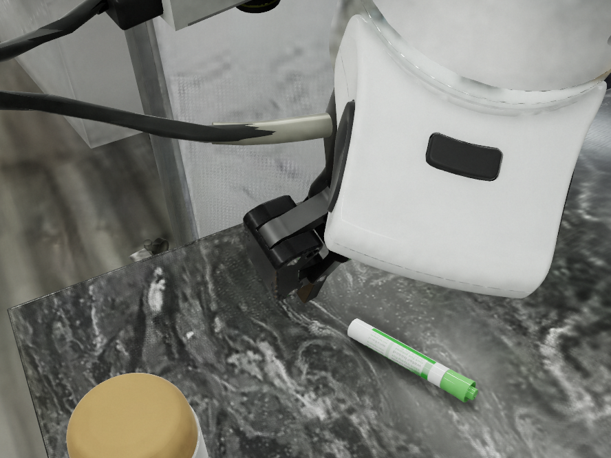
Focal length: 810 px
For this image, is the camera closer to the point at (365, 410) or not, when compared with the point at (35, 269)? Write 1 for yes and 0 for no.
1

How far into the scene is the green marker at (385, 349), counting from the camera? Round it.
67 centimeters

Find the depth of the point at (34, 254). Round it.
225 centimeters

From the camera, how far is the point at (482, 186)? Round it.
22 centimeters

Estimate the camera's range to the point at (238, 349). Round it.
70 centimeters

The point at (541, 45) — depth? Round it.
21 centimeters

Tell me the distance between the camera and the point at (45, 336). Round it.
72 centimeters

